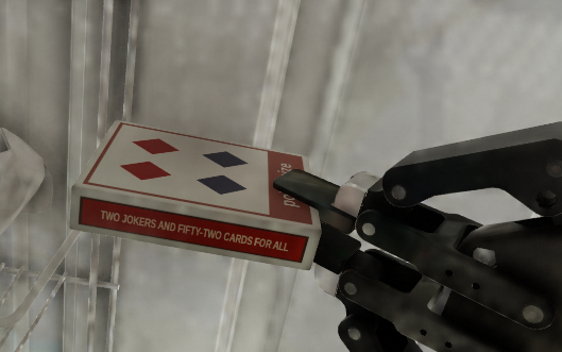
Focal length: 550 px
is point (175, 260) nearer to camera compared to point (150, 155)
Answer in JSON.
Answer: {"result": false}
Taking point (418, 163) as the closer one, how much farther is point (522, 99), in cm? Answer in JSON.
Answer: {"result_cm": 13.3}
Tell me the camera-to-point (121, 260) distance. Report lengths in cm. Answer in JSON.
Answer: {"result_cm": 36.0}
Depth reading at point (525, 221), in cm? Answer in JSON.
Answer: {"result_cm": 19.3}
